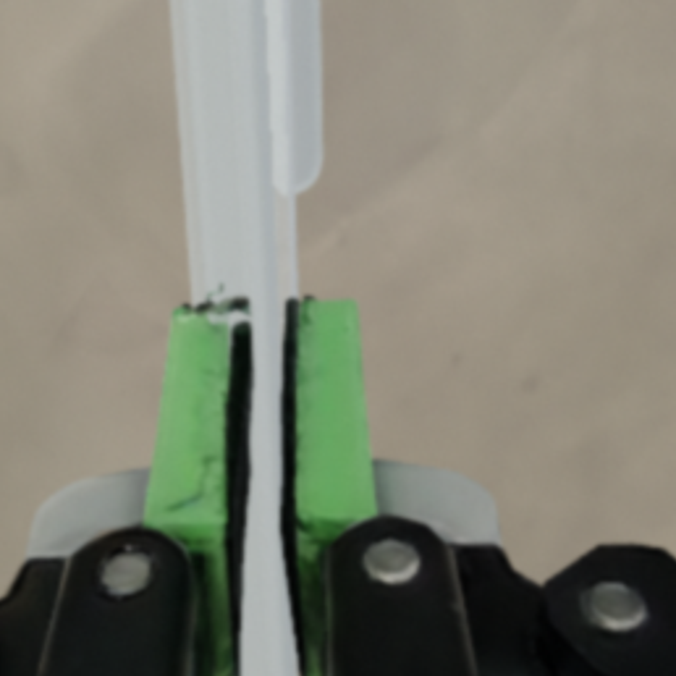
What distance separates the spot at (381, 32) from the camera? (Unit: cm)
Around 40.5 centimetres.

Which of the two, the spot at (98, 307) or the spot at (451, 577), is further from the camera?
The spot at (98, 307).

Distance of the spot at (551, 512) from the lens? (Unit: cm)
Around 46.1 centimetres.

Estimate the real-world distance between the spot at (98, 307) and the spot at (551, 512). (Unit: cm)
Around 17.4 centimetres.

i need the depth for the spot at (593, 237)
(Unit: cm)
Around 42.4 centimetres.

